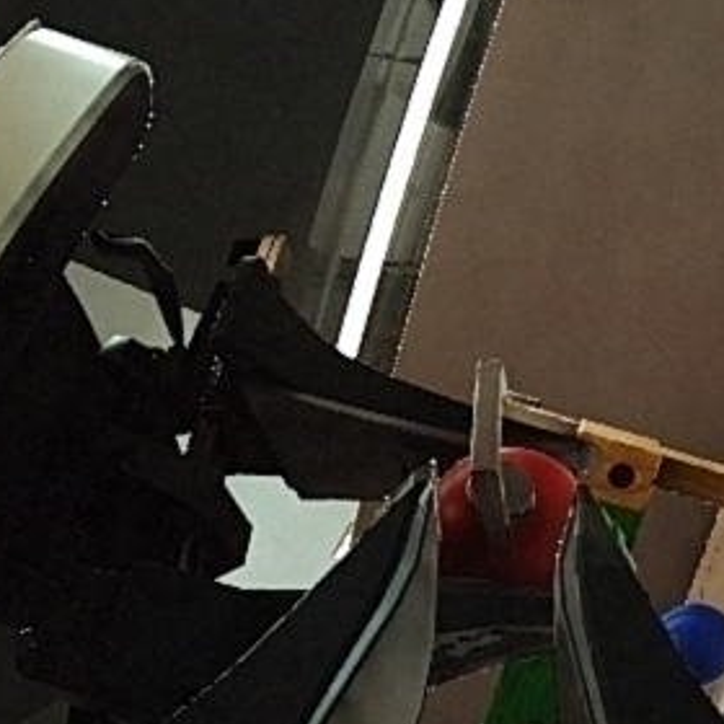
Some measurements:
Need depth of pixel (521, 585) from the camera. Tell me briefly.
It's about 13.4 centimeters away.
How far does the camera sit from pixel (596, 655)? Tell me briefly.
It's 7.3 centimeters away.
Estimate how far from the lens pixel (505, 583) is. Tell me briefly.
13.4 centimeters or so.
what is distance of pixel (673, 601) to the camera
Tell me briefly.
Depth: 58.4 centimeters.
